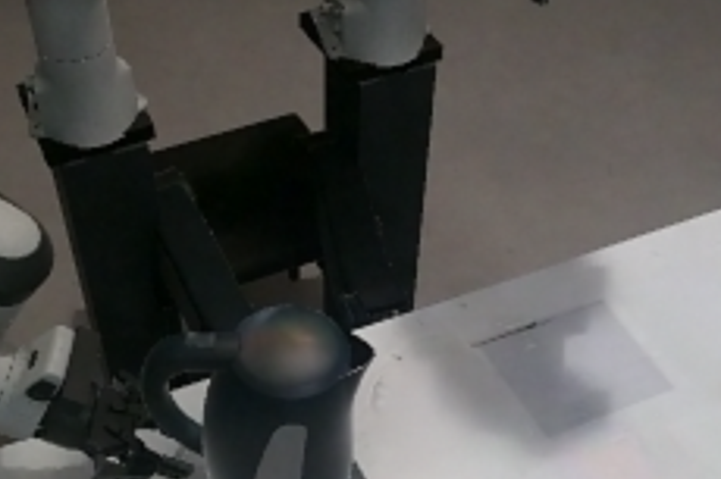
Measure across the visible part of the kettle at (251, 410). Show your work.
Actual size ≈ 21.1 cm
Opposite edges: (141, 388), (353, 431)
Apparent size = sqrt((353 - 141)^2 + (431 - 388)^2) = 216 px
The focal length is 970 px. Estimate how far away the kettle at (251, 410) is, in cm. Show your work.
Distance from the camera = focal length * actual size / apparent size = 970 * 21.1 / 216 = 94.8 cm
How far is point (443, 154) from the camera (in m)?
2.642
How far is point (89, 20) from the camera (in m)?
1.331
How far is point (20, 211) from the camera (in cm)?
94.6
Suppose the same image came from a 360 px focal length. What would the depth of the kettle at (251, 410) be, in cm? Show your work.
Distance from the camera = focal length * actual size / apparent size = 360 * 21.1 / 216 = 35.2 cm
